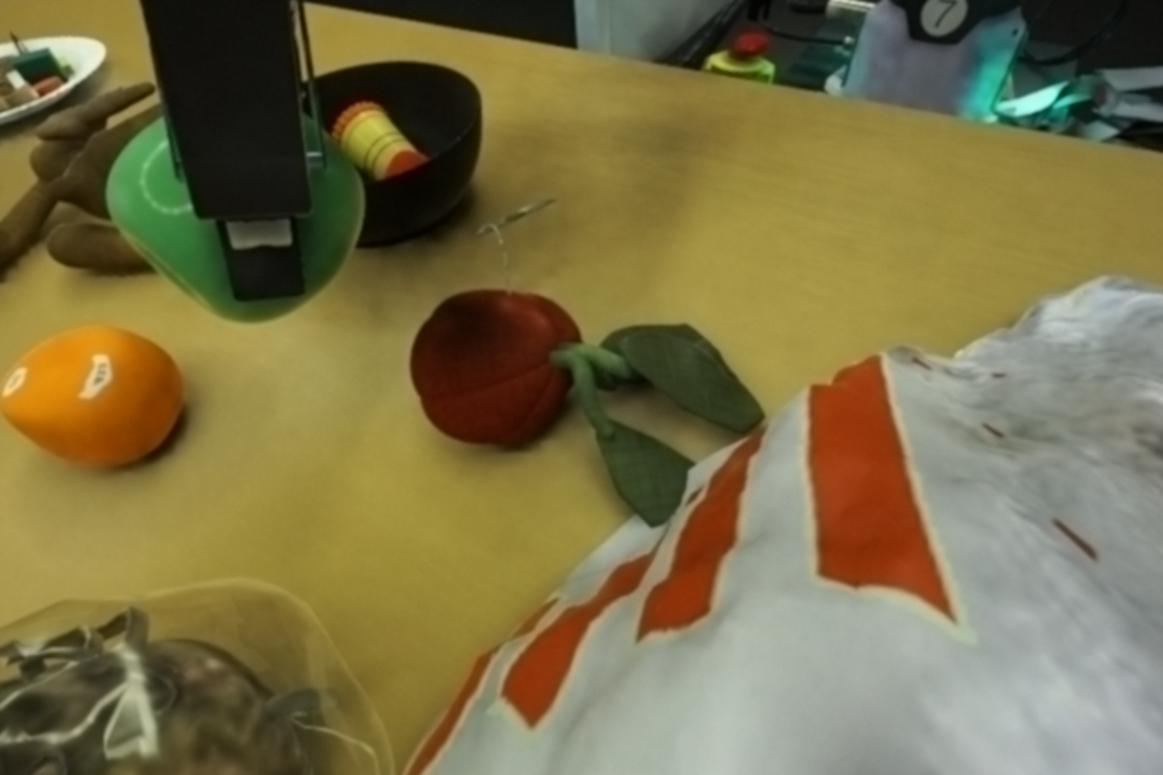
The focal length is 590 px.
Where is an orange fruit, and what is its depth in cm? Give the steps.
Pixel: (47, 396)
Edge pixels: (60, 457), (124, 329)
Span in the image = √((124 - 60)² + (457 - 329)²) = 143 px
Real span ≈ 6.7 cm
Distance from the camera = focal length · real span / span in the image = 590 · 6.7 / 143 = 27.6 cm
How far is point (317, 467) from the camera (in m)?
0.302
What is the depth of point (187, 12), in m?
0.117
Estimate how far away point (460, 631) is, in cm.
24.5
